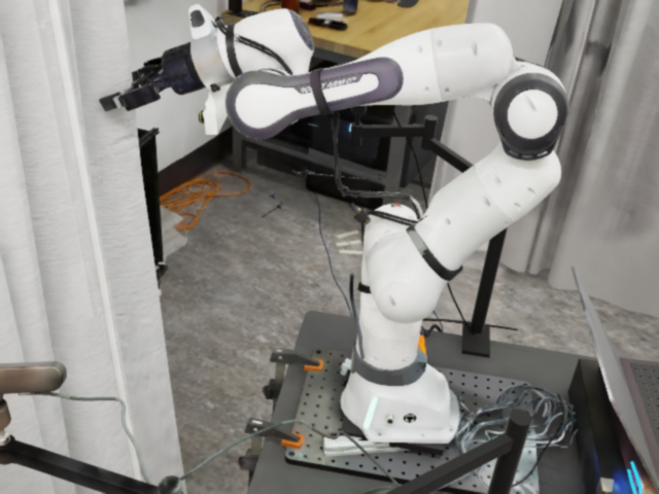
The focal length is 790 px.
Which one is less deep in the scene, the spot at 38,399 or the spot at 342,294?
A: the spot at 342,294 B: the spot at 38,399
B: the spot at 38,399
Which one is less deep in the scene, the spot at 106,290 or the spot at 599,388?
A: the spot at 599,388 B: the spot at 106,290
B: the spot at 106,290
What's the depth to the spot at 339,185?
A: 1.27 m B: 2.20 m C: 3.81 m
A: 1.27 m
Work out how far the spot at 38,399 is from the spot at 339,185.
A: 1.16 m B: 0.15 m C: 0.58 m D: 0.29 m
C: 0.58 m
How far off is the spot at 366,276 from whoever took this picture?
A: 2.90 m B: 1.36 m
B: 1.36 m
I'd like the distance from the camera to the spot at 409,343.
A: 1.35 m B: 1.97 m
A: 1.35 m
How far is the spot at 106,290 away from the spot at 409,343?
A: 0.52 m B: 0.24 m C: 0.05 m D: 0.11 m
A: 0.52 m
